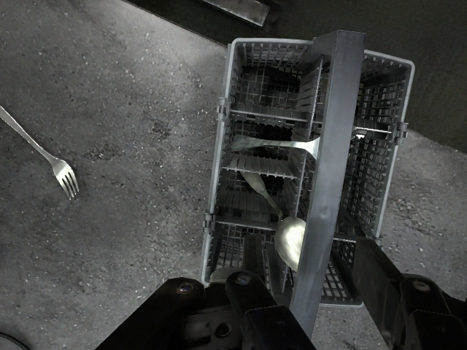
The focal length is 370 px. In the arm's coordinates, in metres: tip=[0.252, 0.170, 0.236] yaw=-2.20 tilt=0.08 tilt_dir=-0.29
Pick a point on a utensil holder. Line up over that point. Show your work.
Utensil holder: at (330, 177)
Going straight down, the gripper lands at: (272, 166)
Offset right in the image ≈ 0.020 m
Offset up in the image ≈ 0.027 m (as if seen from straight overhead; perspective puts the point's pixel below the landing spot)
Image right, in the arm's axes = (cos(yaw), sin(yaw)) = (cos(-2.20), sin(-2.20)) = (-0.589, -0.808)
Image up, in the arm's axes = (-sin(yaw), cos(yaw)) = (0.808, -0.589)
Move = offset right * image right + offset up * image up = 0.020 * (-0.589, -0.808) + 0.027 * (0.808, -0.589) = (0.010, -0.032) m
Goal = tip + move = (0.252, 0.170) + (0.010, -0.032) = (0.262, 0.138) m
Length of the move = sqrt(0.010^2 + (-0.032)^2) = 0.034 m
Lined up before the move (within 0.02 m)? 0.034 >= 0.02, so no
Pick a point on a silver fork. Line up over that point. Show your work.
Silver fork: at (58, 164)
Going straight down, the gripper lands at: (272, 166)
Offset right in the image ≈ -0.256 m
Offset up in the image ≈ -0.007 m
Image right, in the arm's axes = (cos(yaw), sin(yaw)) = (cos(-2.20), sin(-2.20)) = (-0.589, -0.808)
Image up, in the arm's axes = (-sin(yaw), cos(yaw)) = (0.808, -0.589)
Move = offset right * image right + offset up * image up = -0.256 * (-0.589, -0.808) + (-0.007) * (0.808, -0.589) = (0.145, 0.211) m
Goal = tip + move = (0.252, 0.170) + (0.145, 0.211) = (0.397, 0.381) m
Length of the move = sqrt(0.145^2 + 0.211^2) = 0.256 m
Lined up before the move (within 0.02 m)? 0.256 >= 0.02, so no
